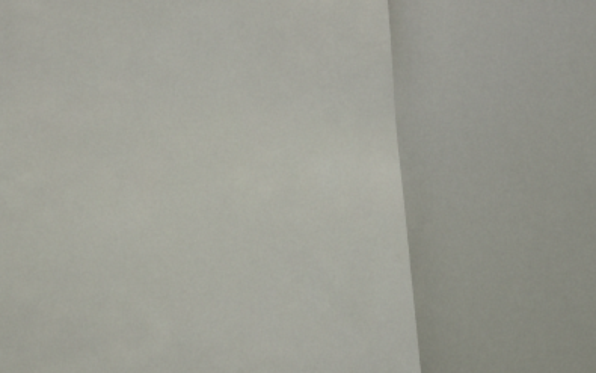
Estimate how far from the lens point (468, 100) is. approx. 17.5cm
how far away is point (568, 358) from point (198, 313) approx. 6.6cm
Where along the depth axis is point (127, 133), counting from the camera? approx. 17.2cm
